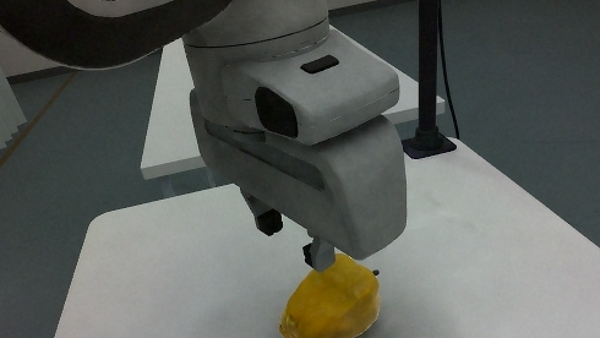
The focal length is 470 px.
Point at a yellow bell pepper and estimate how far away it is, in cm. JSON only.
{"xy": [325, 295], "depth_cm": 42.5}
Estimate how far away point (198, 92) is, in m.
0.279
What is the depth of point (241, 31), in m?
0.240
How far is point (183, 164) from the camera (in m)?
0.880
